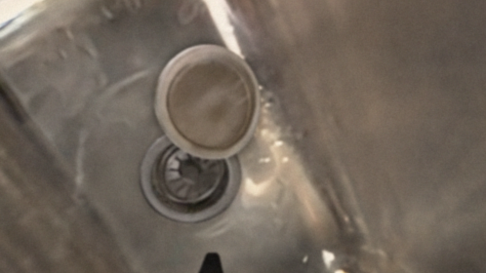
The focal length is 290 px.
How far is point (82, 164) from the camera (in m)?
0.260
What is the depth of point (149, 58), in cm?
24.6
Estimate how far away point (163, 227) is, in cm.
28.7
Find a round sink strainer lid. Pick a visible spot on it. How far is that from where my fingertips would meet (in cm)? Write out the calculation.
Where the fingertips would meet: pixel (212, 262), depth ≈ 11.8 cm
Round sink strainer lid: pixel (221, 103), depth ≈ 25.8 cm
Forward = object depth − fingertip depth = 25.8 − 11.8 = 14.0 cm
Right of the fingertips ≈ 0.0 cm
Down from the fingertips ≈ -9.9 cm
Straight-line distance = √(forward² + right² + down²) = √(14.0² + 0.0² + (-9.9)²) = 17.1 cm
